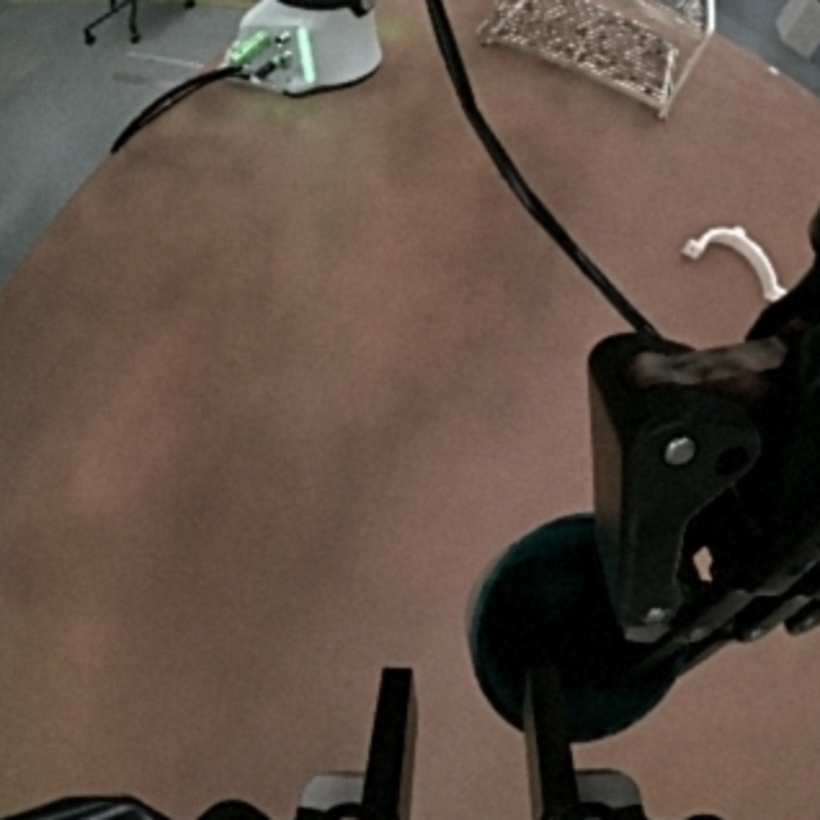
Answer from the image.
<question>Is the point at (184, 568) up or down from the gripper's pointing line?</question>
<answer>down</answer>
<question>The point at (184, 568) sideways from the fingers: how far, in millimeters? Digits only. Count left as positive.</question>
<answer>234</answer>
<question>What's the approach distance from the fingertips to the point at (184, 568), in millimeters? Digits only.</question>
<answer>199</answer>
